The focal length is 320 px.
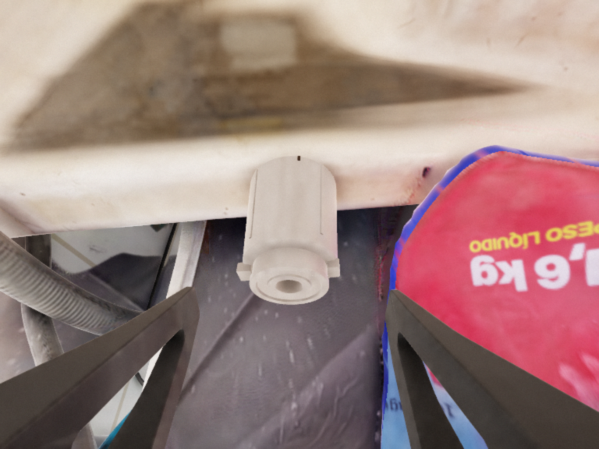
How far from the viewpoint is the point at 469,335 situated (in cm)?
13.9

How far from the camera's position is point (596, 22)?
0.16m

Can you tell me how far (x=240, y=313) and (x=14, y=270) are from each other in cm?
14.0

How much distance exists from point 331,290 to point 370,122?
0.10m

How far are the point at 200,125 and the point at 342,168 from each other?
0.09m

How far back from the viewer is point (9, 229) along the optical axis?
0.695 ft

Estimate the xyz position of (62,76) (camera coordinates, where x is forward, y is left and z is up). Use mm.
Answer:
(229, 172, 107)

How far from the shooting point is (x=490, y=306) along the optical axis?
138mm

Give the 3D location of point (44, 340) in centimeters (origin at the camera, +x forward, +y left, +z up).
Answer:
(21.4, 17.3, -7.8)

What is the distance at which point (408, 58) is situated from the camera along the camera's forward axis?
201 mm

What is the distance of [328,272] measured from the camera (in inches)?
5.56

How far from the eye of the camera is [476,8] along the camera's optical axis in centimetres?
17.6

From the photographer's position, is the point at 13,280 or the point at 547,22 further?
the point at 13,280

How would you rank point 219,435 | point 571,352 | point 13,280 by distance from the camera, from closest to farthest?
point 571,352
point 219,435
point 13,280

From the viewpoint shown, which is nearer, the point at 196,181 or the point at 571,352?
the point at 571,352

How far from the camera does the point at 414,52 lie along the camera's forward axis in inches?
7.86

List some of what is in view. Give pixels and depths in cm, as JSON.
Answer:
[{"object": "plastic cylindrical fitting", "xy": [299, 225], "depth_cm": 13.3}]

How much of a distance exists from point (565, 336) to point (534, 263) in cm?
2.9
